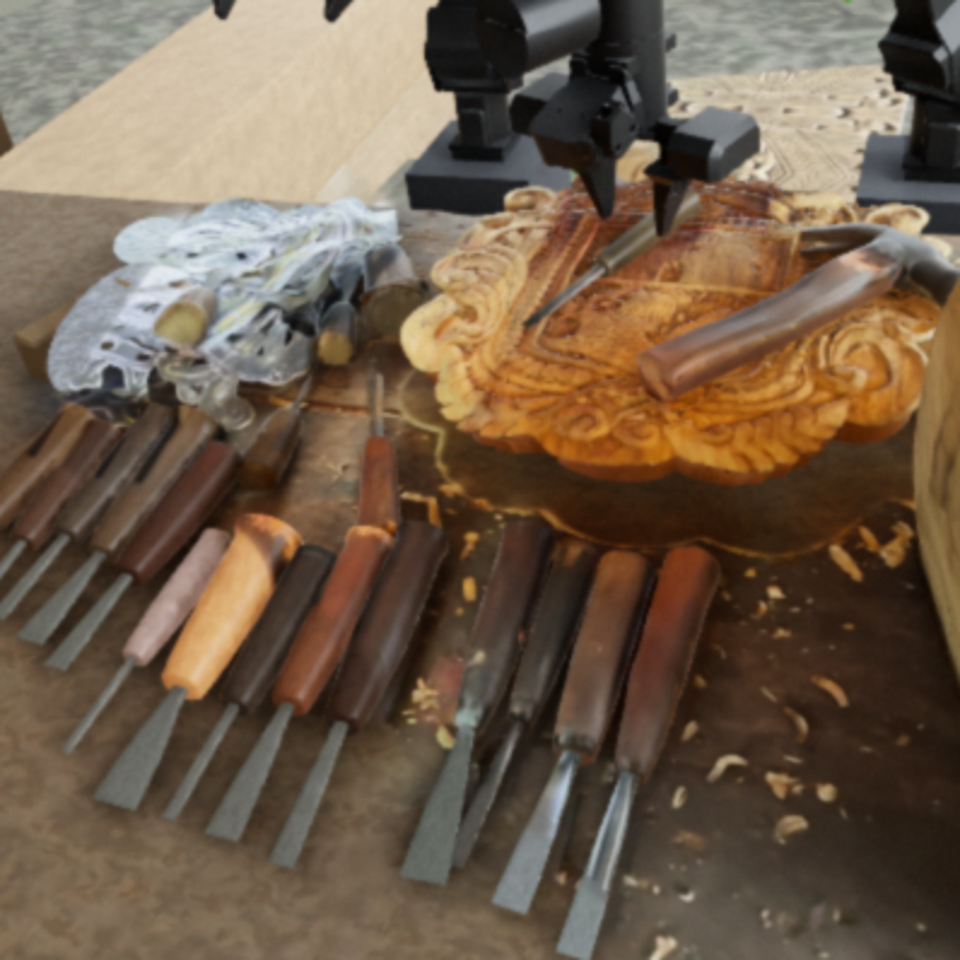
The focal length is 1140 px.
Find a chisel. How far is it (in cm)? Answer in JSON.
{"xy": [194, 650], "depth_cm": 66.4}
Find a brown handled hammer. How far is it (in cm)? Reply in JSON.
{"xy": [802, 309], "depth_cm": 75.8}
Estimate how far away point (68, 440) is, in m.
0.855
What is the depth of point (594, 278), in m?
0.854
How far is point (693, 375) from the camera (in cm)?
72.1
